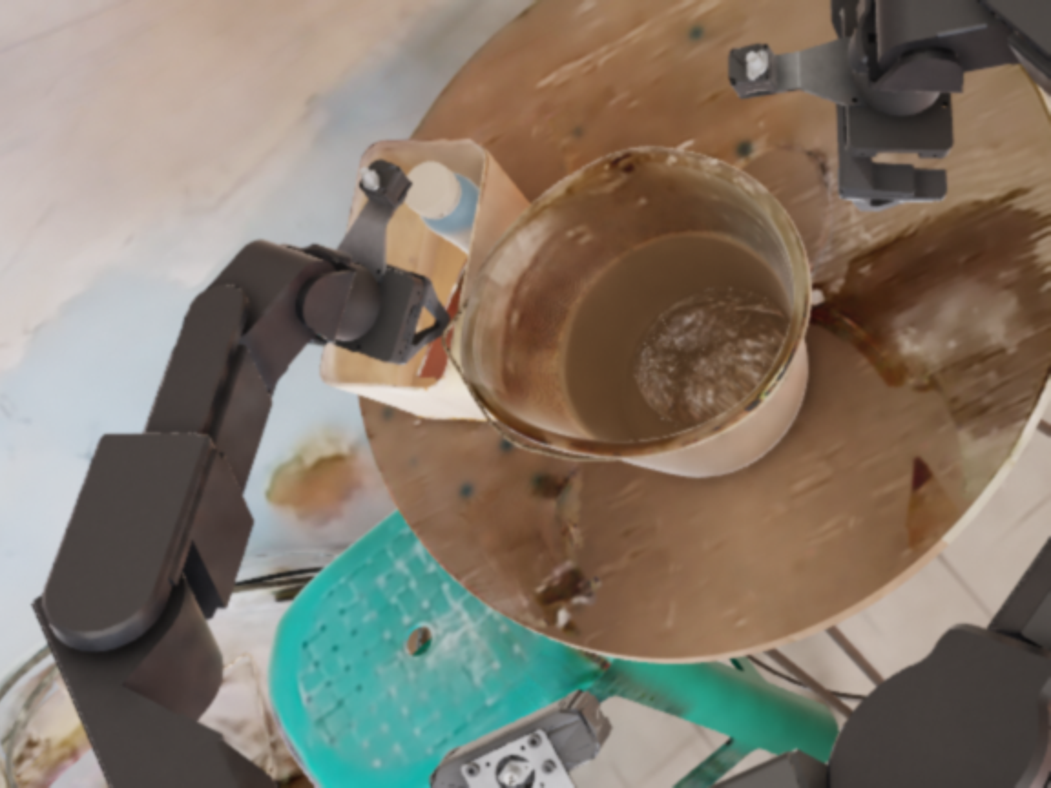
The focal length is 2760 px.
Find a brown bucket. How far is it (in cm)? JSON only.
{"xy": [635, 349], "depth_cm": 206.4}
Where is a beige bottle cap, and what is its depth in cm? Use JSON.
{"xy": [431, 176], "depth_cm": 211.0}
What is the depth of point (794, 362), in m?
1.93
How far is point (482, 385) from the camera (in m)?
2.03
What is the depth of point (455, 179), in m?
2.11
